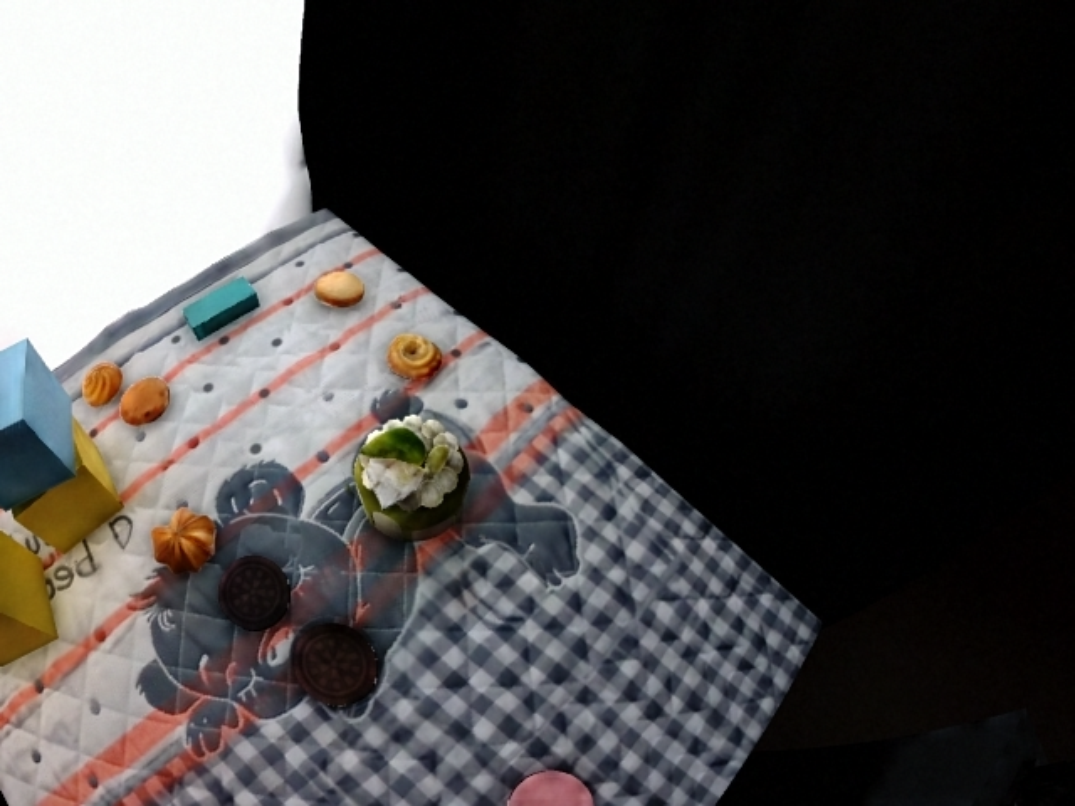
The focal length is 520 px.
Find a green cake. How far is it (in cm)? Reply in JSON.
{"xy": [412, 459], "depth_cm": 27.3}
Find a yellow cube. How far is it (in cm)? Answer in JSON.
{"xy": [89, 509], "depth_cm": 23.8}
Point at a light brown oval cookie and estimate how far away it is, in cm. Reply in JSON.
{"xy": [340, 293], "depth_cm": 39.3}
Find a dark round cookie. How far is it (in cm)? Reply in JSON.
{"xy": [247, 601], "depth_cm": 25.1}
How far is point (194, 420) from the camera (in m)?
0.313
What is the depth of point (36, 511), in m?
0.200
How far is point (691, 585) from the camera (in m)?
0.315
